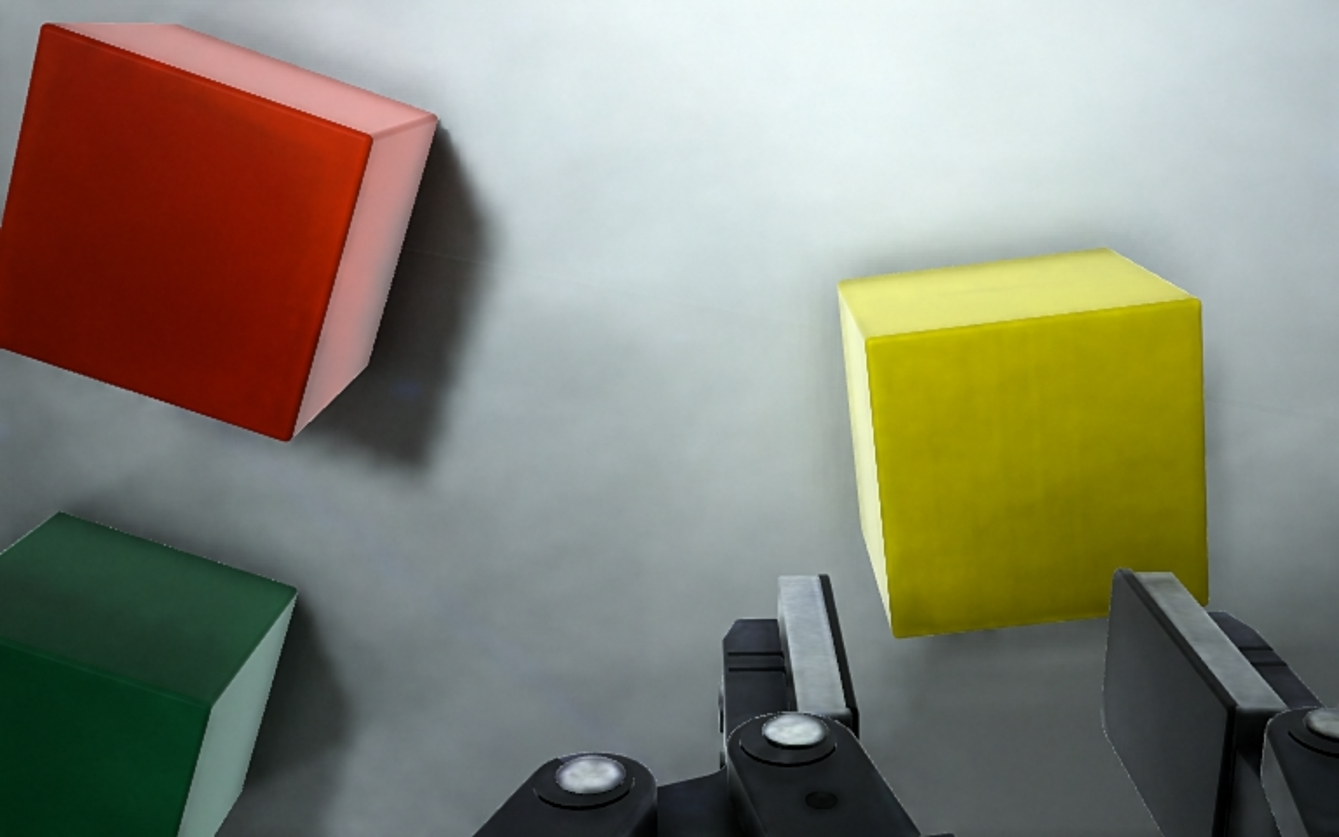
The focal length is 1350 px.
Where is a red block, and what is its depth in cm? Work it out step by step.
Pixel: (239, 279)
Edge pixels: (14, 161), (390, 285)
Size in pixels = sqrt((390 - 14)^2 + (285 - 161)^2) = 396 px
Real size ≈ 6.3 cm
Depth = focal length * real size / size in pixels = 1350 * 6.3 / 396 = 21.5 cm
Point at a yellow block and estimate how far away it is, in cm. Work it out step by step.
Pixel: (1015, 466)
Edge pixels: (854, 459), (1204, 421)
Size in pixels = sqrt((1204 - 854)^2 + (459 - 421)^2) = 352 px
Real size ≈ 5.5 cm
Depth = focal length * real size / size in pixels = 1350 * 5.5 / 352 = 21.1 cm
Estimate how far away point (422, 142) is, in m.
0.234
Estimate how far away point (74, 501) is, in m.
0.265
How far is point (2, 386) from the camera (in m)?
0.259
